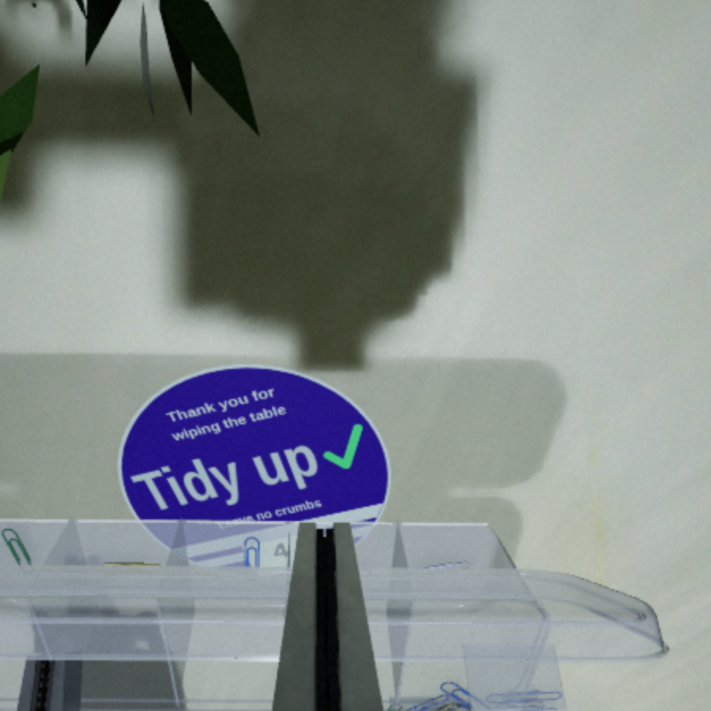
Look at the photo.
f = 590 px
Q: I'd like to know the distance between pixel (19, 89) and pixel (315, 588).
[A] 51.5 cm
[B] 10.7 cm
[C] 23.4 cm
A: B
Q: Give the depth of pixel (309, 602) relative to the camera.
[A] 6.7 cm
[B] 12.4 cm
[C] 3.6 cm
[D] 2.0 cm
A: B
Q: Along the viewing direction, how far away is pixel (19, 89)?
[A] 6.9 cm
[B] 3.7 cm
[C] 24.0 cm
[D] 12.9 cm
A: A
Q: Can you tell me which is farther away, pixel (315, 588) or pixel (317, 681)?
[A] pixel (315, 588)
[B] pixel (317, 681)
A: A
